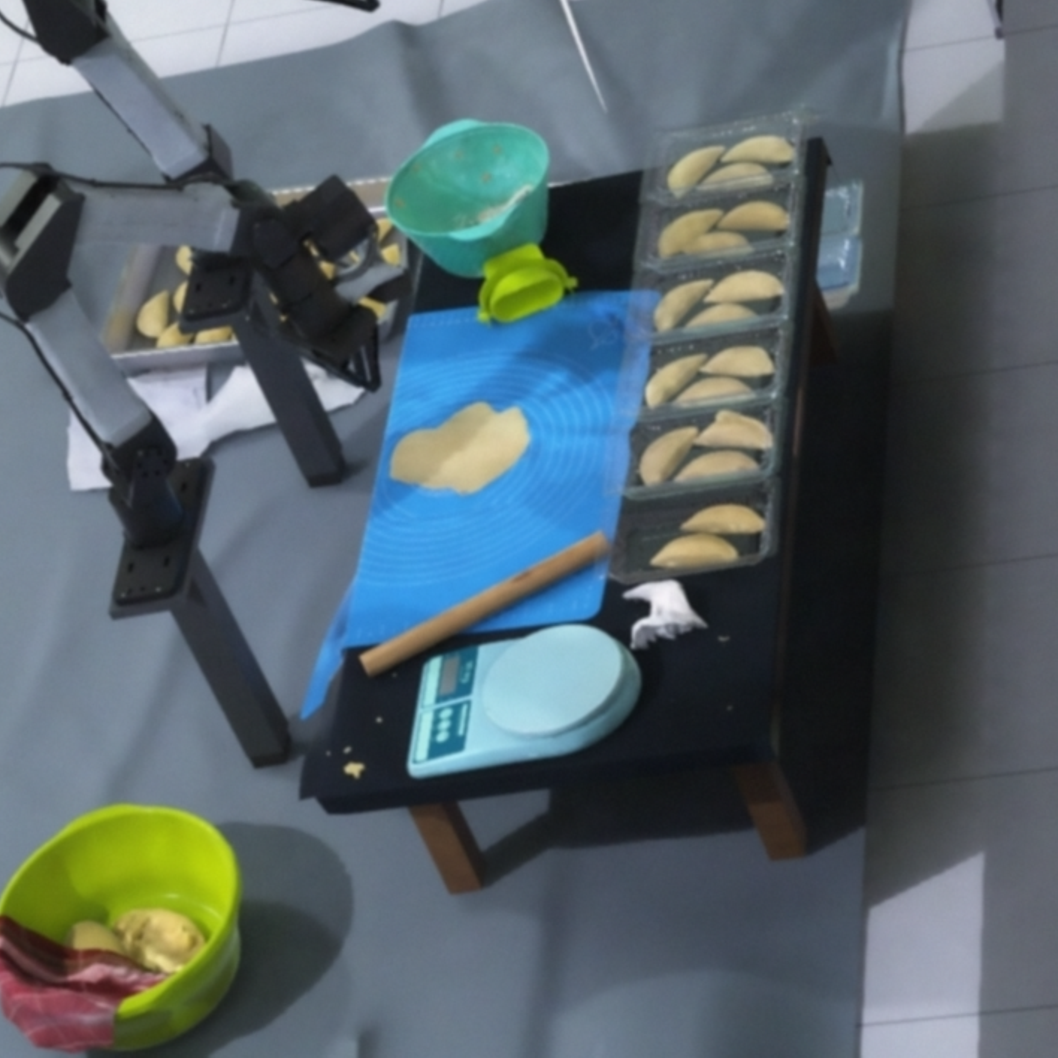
How far would I have to move to get from the red striped cloth at column 51, row 978 to the mint digital kitchen scale at column 525, row 689 in a straight line? Reply in plain English.
=> Just about 2.0 feet.
Q: distance between the teal plastic bowl at column 449, row 223 and the clear plastic tray at column 647, row 450? Reply in plain English.
=> Straight line: 1.7 feet.
What's the distance to the mint digital kitchen scale from the camera position? Reply in plain English.
=> Around 13.9 feet.
